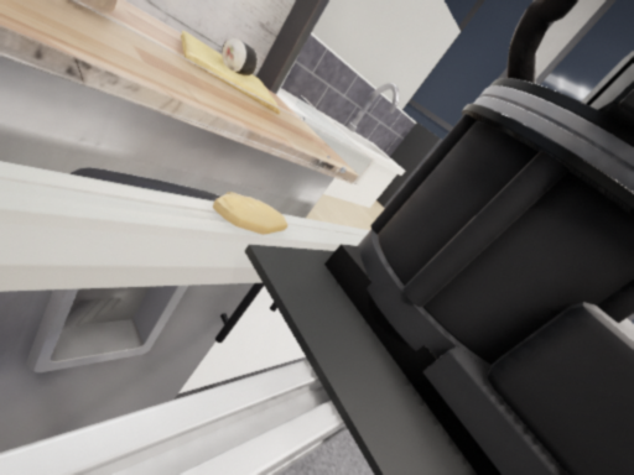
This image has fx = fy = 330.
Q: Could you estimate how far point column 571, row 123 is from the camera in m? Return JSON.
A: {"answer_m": 0.085}
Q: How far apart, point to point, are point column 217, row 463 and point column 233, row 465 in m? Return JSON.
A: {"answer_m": 0.003}
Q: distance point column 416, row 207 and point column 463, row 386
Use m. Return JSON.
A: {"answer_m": 0.062}
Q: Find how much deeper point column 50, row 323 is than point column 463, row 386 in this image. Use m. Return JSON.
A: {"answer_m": 0.192}
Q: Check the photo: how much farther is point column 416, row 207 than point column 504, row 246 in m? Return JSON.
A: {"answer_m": 0.026}
